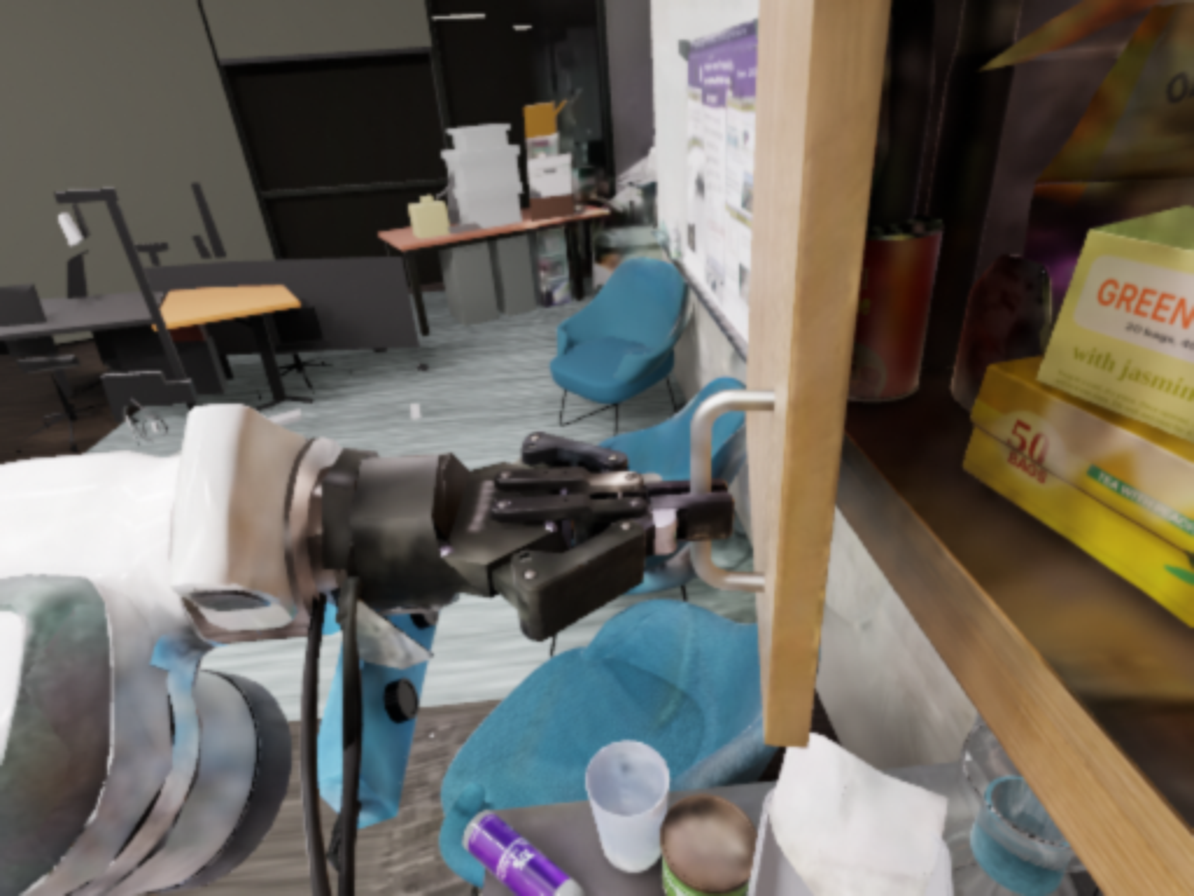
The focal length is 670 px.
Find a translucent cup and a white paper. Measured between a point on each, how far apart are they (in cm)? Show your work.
Translucent cup: pixel (619, 778), depth ≈ 78.0 cm
White paper: pixel (878, 827), depth ≈ 67.9 cm
Difference across the image ≈ 25.9 cm
Depth difference = 78.0 - 67.9 = 10.1 cm
Total distance = √(difference across the image² + depth difference²) = √(25.9² + 10.1²) = 27.8 cm
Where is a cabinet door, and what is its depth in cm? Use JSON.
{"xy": [787, 407], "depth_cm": 22.4}
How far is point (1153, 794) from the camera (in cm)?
21.4
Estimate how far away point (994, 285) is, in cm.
40.8
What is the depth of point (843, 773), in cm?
69.8
